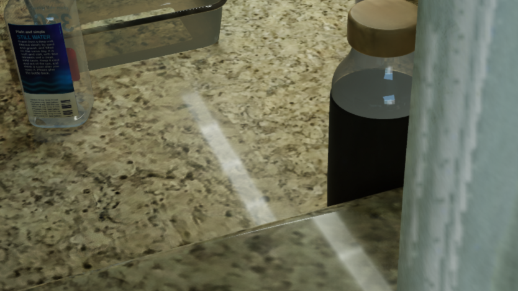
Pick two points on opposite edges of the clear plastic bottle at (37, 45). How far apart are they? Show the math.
Physical size: about 6.9 cm
Endpoints: (11, 50), (83, 37)
Size in the image = sqrt((83 - 11)^2 + (50 - 37)^2) = 73 px
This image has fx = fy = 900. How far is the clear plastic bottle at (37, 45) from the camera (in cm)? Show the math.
Depth = focal length * physical size / size in the image = 900 * 6.9 / 73 = 85.1 cm
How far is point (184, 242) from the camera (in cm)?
76.5
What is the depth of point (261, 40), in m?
1.043
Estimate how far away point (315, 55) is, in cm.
101.5
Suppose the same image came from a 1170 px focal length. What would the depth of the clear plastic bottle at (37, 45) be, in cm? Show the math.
Depth = focal length * physical size / size in the image = 1170 * 6.9 / 73 = 110.6 cm
